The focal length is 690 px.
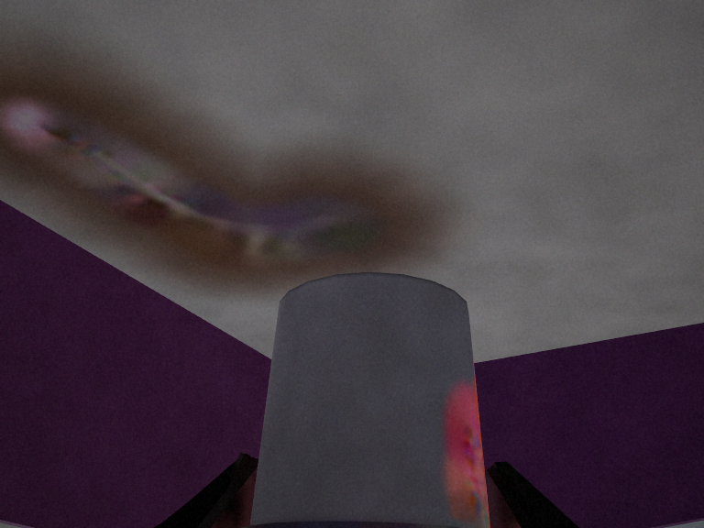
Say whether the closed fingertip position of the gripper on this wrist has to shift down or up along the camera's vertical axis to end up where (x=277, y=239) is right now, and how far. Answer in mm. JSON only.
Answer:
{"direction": "up", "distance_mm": 46}

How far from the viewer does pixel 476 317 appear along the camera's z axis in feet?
0.703

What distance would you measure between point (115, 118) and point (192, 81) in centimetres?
2.1

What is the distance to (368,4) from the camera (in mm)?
119

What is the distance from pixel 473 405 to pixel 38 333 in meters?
0.109

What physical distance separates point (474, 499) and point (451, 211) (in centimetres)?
7.4

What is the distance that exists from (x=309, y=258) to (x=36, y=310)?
2.77 inches

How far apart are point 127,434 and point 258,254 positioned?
2.34 inches

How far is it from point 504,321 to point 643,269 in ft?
0.148

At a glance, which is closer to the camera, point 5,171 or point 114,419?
point 5,171

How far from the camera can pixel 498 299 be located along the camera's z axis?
20.4 cm

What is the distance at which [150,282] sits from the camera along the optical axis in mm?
202

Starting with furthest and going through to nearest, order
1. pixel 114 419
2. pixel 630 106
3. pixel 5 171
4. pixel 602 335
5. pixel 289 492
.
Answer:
pixel 602 335 > pixel 114 419 > pixel 5 171 > pixel 630 106 > pixel 289 492

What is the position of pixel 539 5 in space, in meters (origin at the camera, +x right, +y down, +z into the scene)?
(0.032, -0.045, 0.118)

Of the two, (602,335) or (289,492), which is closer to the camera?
(289,492)

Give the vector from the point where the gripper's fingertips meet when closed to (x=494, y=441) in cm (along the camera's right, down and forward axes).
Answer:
(4.3, 1.9, 8.5)

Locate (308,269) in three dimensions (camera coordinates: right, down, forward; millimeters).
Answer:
(-12, 1, 193)

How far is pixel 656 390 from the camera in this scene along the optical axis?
0.686 feet

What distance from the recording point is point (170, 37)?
0.415 feet

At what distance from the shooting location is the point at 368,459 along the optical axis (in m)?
0.111

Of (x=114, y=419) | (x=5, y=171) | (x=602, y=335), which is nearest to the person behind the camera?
(x=5, y=171)

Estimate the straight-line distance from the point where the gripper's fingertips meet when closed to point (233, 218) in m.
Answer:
0.069

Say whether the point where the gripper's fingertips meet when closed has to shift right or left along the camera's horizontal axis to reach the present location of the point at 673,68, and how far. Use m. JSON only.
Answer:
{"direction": "right", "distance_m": 0.057}

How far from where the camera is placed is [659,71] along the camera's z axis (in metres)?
0.130

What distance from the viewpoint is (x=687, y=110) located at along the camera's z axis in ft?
0.453

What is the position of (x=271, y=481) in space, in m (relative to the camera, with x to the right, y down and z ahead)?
(-0.014, 0.037, 0.117)

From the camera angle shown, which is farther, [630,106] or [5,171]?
[5,171]
